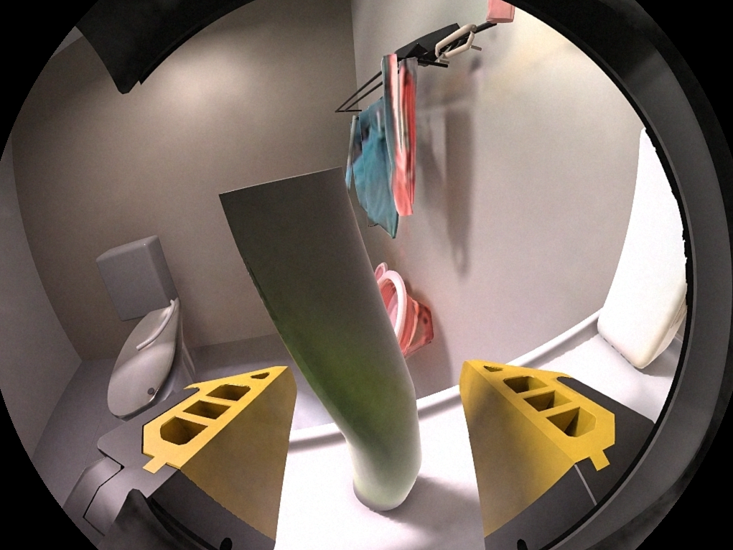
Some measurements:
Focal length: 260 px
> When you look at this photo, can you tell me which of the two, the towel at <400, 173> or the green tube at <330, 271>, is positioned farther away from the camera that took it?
the towel
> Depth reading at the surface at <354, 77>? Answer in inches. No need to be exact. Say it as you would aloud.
forty-one inches
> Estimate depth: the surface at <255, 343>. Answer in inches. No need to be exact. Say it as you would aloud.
fifty-six inches
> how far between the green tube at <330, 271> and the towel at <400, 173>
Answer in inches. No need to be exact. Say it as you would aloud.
twenty inches
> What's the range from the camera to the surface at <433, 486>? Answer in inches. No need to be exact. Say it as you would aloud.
five inches
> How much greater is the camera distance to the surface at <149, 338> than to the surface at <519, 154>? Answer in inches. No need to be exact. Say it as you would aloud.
seventeen inches
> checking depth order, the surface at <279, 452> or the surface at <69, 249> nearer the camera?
the surface at <279, 452>
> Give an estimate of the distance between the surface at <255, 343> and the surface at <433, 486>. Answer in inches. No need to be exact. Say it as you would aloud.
fifty-nine inches
